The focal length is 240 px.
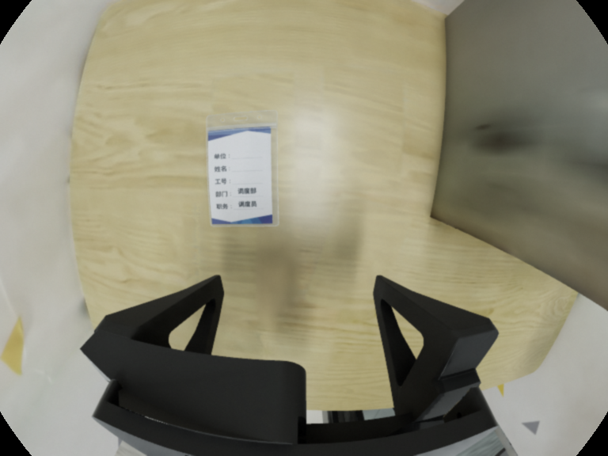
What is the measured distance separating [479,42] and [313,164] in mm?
216

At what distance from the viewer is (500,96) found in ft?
0.429

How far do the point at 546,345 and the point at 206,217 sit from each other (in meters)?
0.760

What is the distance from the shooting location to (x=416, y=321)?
0.082 m

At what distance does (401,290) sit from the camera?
10.1 cm

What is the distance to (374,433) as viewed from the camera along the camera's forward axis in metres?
0.068

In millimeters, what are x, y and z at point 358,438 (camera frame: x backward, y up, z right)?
(-67, -80, 20)

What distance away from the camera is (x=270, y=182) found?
241 mm

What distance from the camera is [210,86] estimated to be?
0.216m

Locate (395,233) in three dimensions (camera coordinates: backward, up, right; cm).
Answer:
(-25.7, -0.7, 10.1)

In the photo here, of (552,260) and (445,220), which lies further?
(445,220)

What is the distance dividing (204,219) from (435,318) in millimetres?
240

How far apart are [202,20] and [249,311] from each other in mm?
355

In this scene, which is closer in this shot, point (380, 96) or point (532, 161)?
point (532, 161)

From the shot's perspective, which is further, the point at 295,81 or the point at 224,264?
the point at 224,264

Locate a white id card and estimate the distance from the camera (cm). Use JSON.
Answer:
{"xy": [233, 186], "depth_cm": 24.1}

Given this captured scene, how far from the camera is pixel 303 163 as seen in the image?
238mm

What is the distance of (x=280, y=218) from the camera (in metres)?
0.252
